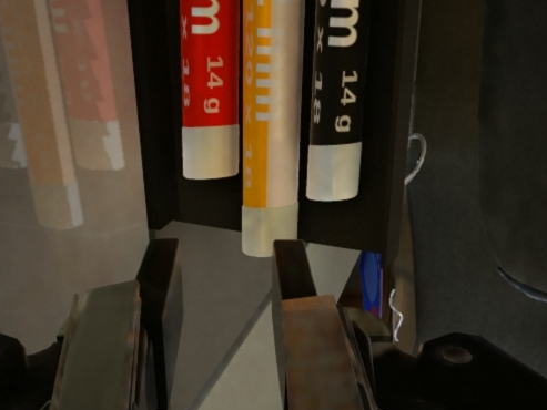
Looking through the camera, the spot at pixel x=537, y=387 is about 8.9 cm away.
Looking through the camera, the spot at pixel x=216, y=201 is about 20.5 cm away.
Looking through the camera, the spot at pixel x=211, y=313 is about 25.7 cm away.
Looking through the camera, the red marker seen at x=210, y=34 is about 16.8 cm away.
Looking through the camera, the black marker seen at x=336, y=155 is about 16.6 cm away.
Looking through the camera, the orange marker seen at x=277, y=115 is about 17.0 cm away.
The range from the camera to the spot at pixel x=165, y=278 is 12.0 cm.
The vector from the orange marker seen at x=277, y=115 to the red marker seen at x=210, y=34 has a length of 2.9 cm.
